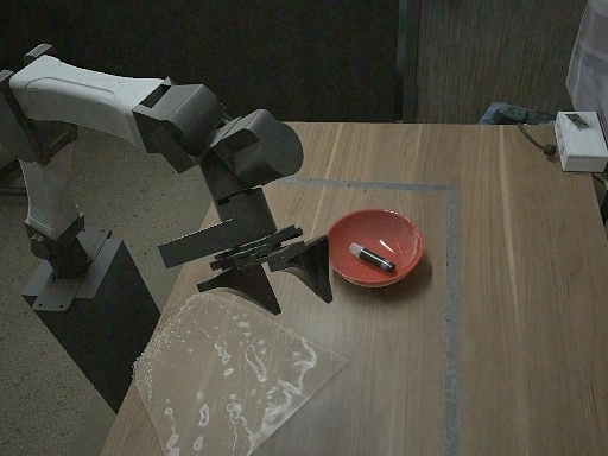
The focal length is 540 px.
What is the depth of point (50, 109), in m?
0.632
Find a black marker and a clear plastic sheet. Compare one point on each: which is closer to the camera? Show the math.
Black marker: pixel (382, 264), depth: about 88.9 cm
Clear plastic sheet: pixel (211, 390), depth: about 79.1 cm
Comparison: 79.1 < 88.9
Closer to the camera: clear plastic sheet
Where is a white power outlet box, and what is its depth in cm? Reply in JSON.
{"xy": [576, 156], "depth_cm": 99.8}
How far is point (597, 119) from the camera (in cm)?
106.2
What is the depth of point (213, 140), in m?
0.579
